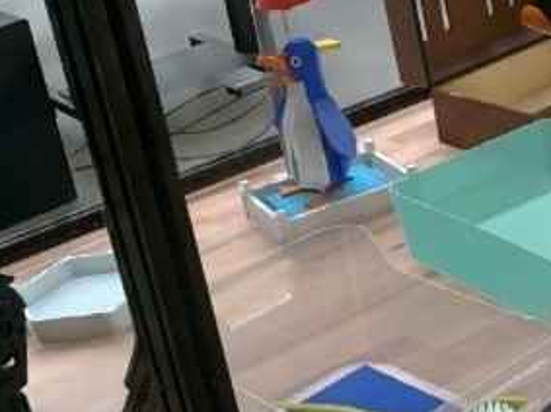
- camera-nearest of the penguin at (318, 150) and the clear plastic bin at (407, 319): the clear plastic bin
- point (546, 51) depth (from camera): 1.5 meters
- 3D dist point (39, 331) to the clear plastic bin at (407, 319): 0.3 meters
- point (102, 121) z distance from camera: 0.6 meters
